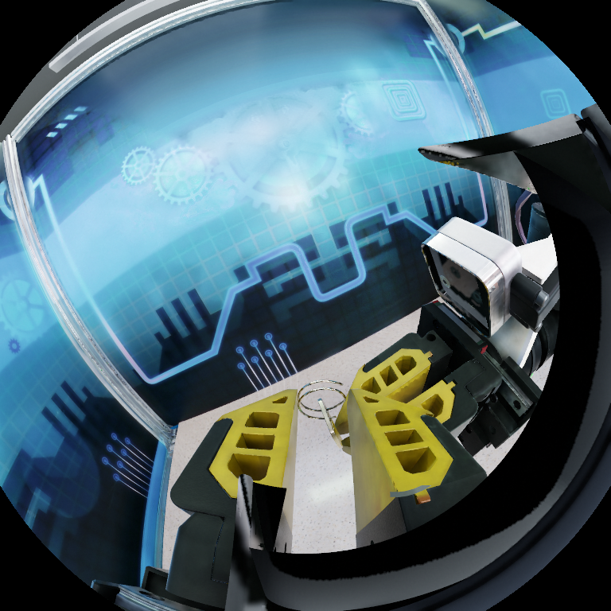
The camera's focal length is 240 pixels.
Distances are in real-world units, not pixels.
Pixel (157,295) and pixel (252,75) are 50.5 centimeters apart.
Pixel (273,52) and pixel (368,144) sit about 30.6 centimeters from each other.
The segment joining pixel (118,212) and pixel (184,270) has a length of 19.8 centimeters.
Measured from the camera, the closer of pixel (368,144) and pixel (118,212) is pixel (118,212).
